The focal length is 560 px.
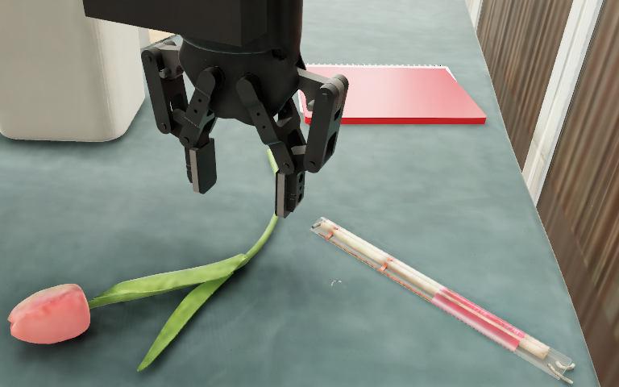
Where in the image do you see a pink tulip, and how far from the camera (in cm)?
(40, 313), 33.7 cm

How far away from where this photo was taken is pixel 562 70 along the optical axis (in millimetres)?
832

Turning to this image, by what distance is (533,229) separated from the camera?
1.576 ft

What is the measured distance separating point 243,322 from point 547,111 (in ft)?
2.231

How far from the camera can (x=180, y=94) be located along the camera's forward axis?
15.59 inches

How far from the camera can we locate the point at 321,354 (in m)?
0.358

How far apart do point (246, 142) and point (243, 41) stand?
335mm

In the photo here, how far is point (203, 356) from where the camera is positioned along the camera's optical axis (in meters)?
0.352

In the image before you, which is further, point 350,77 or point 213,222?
point 350,77

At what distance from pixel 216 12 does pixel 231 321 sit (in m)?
0.209

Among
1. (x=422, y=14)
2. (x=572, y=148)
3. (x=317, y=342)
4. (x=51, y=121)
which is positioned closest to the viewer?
(x=317, y=342)

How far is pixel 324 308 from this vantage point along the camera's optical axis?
1.286 feet

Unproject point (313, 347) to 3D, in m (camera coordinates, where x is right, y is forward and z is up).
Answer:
(0.003, 0.362, -0.099)

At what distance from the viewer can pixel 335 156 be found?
0.572m

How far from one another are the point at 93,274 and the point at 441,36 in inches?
27.69

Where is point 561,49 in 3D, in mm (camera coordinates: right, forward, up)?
(371, 829, 212)

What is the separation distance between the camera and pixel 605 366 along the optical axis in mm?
638

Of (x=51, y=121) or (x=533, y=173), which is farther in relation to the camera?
(x=533, y=173)
